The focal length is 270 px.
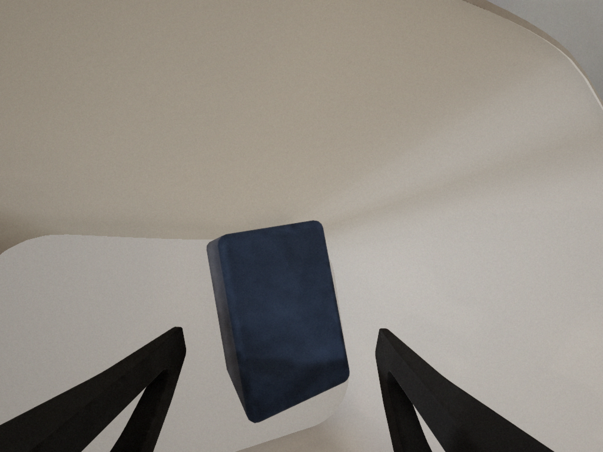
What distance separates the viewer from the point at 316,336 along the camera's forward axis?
11.0 cm

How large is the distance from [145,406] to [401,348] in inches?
3.41

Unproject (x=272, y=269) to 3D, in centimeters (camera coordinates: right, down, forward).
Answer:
(-1.1, 1.7, 10.5)

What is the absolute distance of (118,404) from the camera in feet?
0.235

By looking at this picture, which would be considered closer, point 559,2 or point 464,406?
point 464,406

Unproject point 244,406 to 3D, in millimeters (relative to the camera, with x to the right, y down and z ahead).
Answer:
(-21, 66, 100)

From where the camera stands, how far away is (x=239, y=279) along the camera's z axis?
10.0 cm

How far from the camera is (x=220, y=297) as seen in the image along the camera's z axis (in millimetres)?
116

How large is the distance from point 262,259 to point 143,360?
4.8cm

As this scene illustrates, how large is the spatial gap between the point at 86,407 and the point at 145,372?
0.022 meters

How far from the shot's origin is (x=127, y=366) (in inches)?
3.04

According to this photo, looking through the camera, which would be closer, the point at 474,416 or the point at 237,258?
the point at 474,416

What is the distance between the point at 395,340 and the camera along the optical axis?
94 mm

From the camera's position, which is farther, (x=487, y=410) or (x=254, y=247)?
(x=254, y=247)

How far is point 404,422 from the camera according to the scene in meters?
0.086

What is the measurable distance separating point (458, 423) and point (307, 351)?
6.0 cm

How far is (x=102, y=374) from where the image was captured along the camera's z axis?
74 mm
